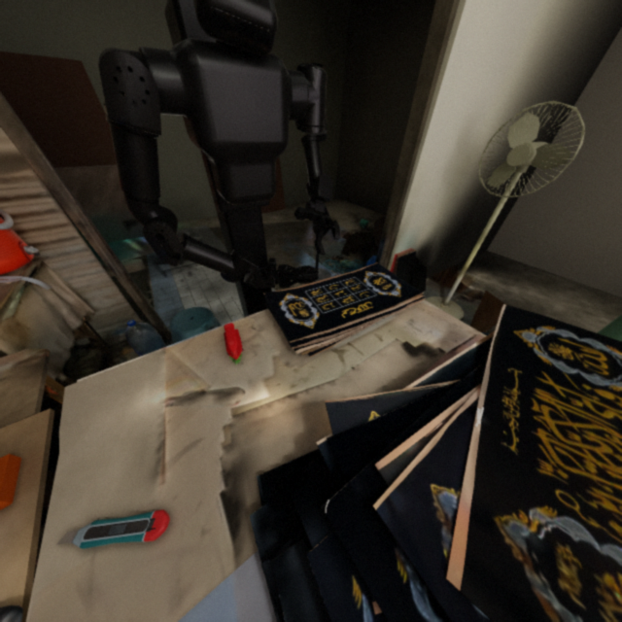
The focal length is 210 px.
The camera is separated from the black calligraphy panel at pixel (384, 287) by 84 centimeters.
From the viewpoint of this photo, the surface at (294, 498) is 29 centimeters away.
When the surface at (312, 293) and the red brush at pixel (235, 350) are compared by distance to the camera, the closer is the red brush at pixel (235, 350).
